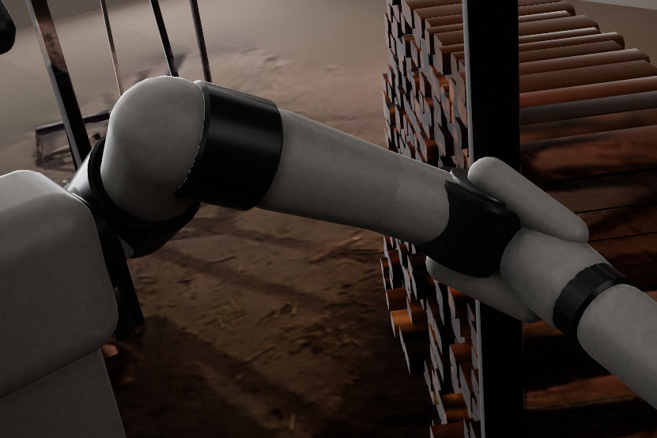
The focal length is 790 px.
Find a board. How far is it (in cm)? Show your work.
Position in the image: (617, 156)
Edge pixels: (630, 128), (636, 173)
Size in the image = sqrt((636 - 630)^2 + (173 - 128)^2) = 45 px
Physical size: about 6.3 cm
Depth = focal length * physical size / size in the image = 790 * 6.3 / 45 = 110.6 cm
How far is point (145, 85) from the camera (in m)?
0.549
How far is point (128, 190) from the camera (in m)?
0.574
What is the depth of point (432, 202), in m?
0.632
